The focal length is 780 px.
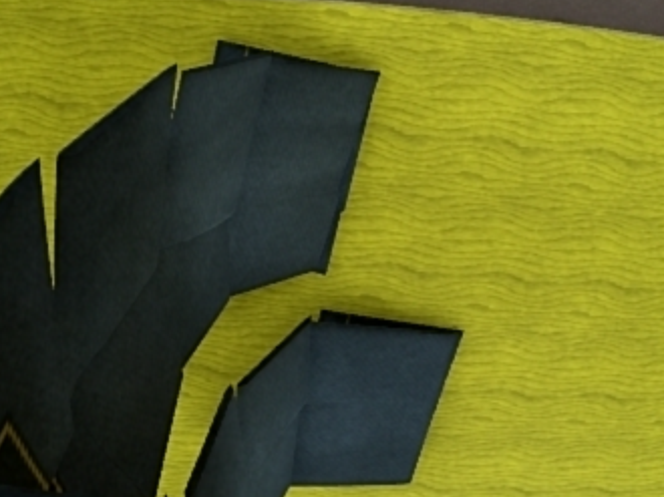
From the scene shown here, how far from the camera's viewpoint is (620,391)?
480 mm

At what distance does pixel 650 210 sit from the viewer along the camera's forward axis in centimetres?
43.0

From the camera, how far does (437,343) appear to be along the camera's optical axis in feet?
1.49

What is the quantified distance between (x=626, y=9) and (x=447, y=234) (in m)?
0.20

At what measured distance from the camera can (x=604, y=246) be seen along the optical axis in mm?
439

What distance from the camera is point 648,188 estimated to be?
0.42 m

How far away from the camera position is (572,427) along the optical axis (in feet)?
1.61

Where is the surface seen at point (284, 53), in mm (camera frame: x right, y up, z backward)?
(-25, 102, -396)

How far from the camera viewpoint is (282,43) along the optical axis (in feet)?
1.29

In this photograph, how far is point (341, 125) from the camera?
391mm

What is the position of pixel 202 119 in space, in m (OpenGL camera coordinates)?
(-0.047, 0.046, -0.274)

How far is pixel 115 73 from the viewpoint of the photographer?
1.312 ft

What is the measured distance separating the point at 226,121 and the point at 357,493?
1.010 feet

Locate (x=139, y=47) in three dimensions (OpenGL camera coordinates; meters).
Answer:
(-0.102, 0.106, -0.394)
